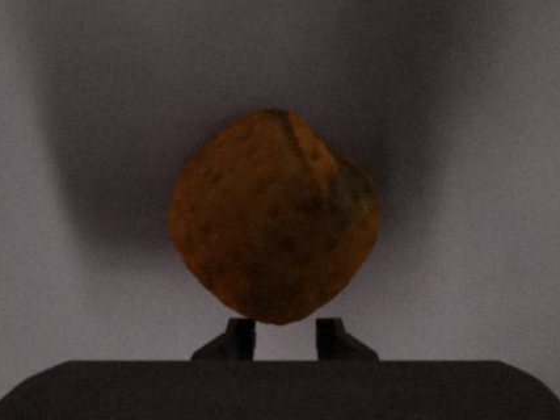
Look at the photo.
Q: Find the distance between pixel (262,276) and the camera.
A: Seen from the camera, pixel (262,276) lies at a depth of 13.0 centimetres.
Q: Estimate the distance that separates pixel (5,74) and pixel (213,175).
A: The vector from pixel (5,74) to pixel (213,175) has a length of 17.1 centimetres.
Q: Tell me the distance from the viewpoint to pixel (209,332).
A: Relative to the camera, pixel (209,332) sits at a depth of 23.7 centimetres.
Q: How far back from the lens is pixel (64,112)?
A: In camera coordinates, pixel (64,112) has a depth of 20.3 centimetres.
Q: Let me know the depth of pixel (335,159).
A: In this image, the depth of pixel (335,159) is roughly 14.4 centimetres.
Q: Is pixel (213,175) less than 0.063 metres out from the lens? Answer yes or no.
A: no
